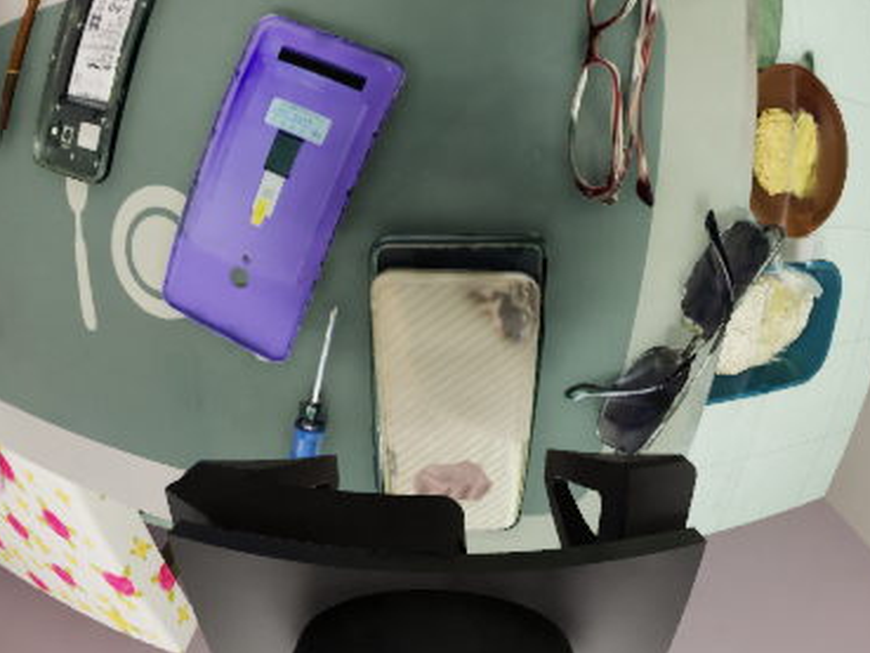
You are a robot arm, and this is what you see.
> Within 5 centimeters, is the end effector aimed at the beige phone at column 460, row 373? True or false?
true
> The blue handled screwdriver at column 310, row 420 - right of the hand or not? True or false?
false
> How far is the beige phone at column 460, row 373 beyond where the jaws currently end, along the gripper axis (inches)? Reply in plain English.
Moving straight along its axis, the tool tip reaches the level of the beige phone at column 460, row 373 after 0.8 inches.
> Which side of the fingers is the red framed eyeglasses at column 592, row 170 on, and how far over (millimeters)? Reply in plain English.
To line the gripper up with the red framed eyeglasses at column 592, row 170, it needs to move 62 millimeters to the right.
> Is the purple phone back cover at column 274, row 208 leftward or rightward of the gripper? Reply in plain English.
In this image, the purple phone back cover at column 274, row 208 sits on the gripper's left.
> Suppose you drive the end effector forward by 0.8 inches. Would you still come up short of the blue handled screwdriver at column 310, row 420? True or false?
true
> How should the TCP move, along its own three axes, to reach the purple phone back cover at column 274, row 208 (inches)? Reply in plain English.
Measured from the fingertips in the gripper's frame, the purple phone back cover at column 274, row 208 lies 2.9 inches to the left, 4.2 inches up and 0.9 inches forward.
